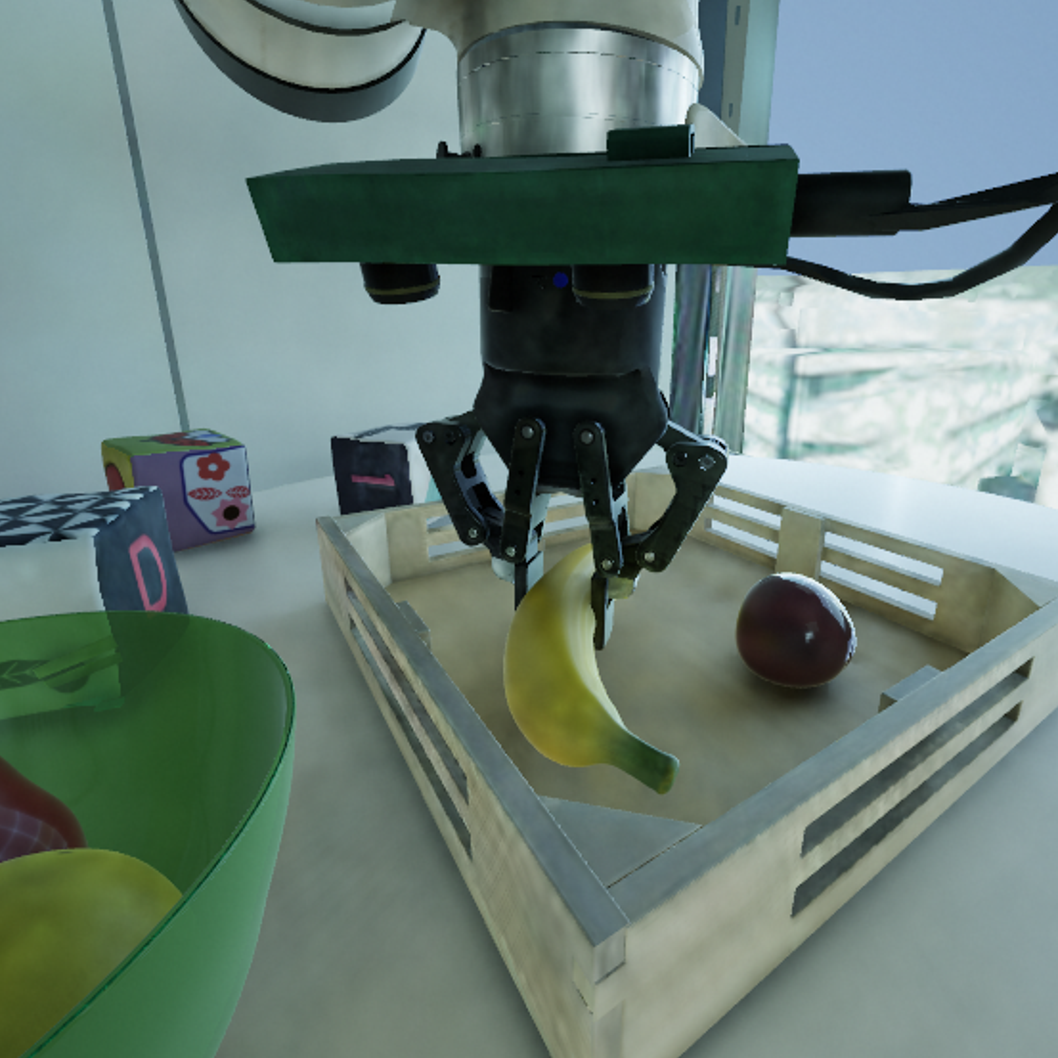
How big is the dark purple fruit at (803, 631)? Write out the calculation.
Actual span ≈ 5.3 cm
Edges: (735, 631), (853, 631)
Apparent span = 853 - 735 = 118 px
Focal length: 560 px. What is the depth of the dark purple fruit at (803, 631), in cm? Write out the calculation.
Depth = focal length × actual span / apparent span = 560 × 5.3 / 118 = 25.2 cm
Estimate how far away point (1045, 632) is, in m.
0.223
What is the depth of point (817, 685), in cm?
26.9
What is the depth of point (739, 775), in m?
0.214
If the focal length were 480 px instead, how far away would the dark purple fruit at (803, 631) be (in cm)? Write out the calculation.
Depth = focal length × actual span / apparent span = 480 × 5.3 / 118 = 21.6 cm
